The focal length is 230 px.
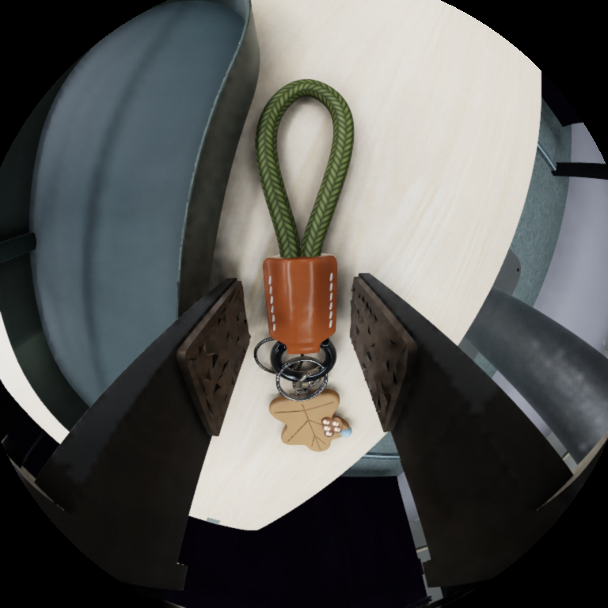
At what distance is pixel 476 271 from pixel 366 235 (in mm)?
59

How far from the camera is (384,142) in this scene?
0.067 m

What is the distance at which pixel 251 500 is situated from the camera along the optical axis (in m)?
0.171

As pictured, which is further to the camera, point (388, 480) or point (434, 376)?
point (388, 480)

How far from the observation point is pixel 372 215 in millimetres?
78

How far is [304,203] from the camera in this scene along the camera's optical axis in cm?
7.6

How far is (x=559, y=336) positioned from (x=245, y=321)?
1.521 feet

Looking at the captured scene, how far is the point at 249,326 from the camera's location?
3.70 inches

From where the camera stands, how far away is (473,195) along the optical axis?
0.074m

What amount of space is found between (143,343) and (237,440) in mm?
83

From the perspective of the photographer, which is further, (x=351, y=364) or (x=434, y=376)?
(x=351, y=364)

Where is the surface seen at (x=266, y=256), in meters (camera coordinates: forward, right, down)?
(0.083, -0.014, -0.017)

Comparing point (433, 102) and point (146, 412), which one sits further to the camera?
point (433, 102)

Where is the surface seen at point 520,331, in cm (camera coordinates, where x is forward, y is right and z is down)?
(28.2, 39.2, 4.9)

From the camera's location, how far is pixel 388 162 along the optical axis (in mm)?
70

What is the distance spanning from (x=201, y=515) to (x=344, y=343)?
14.45 inches

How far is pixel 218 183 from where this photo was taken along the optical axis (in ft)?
0.204
